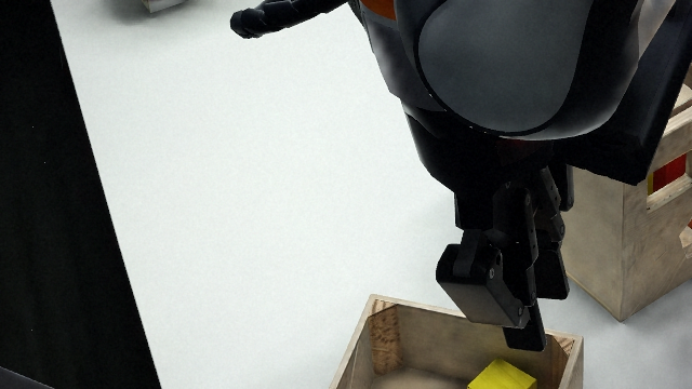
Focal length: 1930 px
[INFO] nearer of the spot at (174, 363) and the spot at (78, 377): the spot at (174, 363)
[INFO] greater camera distance (the spot at (338, 86), the spot at (588, 174)): the spot at (338, 86)
[INFO] spatial distance the spot at (131, 300) to the spot at (409, 222): 1.04 metres
[INFO] viewer distance to the spot at (131, 300): 2.27 metres
[INFO] the spot at (409, 222) range from camera: 1.28 metres
[INFO] the spot at (307, 330) distance to camera: 1.22 metres
